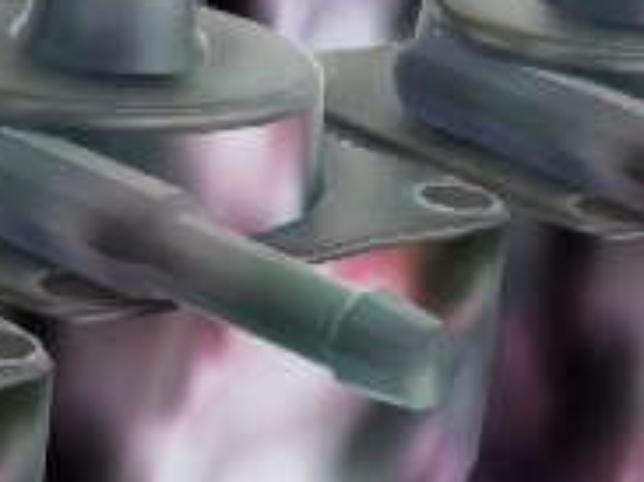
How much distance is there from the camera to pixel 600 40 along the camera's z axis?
0.797 feet

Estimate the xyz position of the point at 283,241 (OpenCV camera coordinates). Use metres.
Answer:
(-0.002, 0.000, 0.221)

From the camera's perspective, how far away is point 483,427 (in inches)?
9.48

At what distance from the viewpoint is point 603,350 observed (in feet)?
0.767

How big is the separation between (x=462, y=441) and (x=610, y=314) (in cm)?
1.3

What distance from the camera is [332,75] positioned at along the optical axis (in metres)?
0.258

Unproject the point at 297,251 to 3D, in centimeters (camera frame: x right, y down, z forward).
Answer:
(-0.2, 0.1, 21.9)

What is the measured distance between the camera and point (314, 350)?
19.8 cm

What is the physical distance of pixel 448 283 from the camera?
228mm

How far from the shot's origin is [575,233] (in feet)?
0.760

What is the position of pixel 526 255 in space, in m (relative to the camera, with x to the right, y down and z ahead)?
(0.014, 0.001, 0.235)

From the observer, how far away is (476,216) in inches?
9.05

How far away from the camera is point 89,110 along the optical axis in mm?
216
